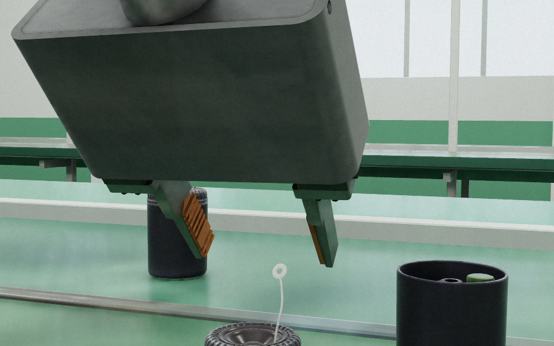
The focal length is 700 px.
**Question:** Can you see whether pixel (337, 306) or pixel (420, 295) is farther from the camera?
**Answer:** Pixel (337, 306).

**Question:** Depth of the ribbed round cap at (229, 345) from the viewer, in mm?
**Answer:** 418 millimetres.

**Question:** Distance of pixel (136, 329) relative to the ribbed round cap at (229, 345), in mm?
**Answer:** 140 millimetres.

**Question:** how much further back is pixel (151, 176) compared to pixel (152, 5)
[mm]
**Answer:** 67 millimetres.

